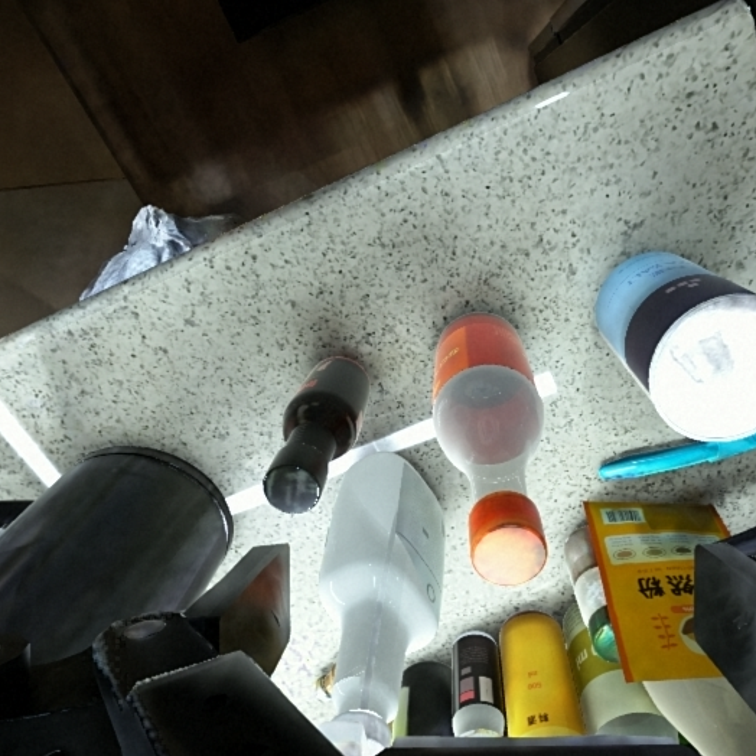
end-effector offset to the salt canister: Right by 4.7 inches, up by 2.5 inches, forward by 6.6 inches
hand lateral shift for the spray bottle near (375, 551): Left by 2.3 inches
planar TCP move to the surface at (645, 703): Right by 5.5 inches, down by 8.6 inches
end-effector offset to the bottle near (533, 658): Right by 2.5 inches, down by 8.5 inches, forward by 13.8 inches
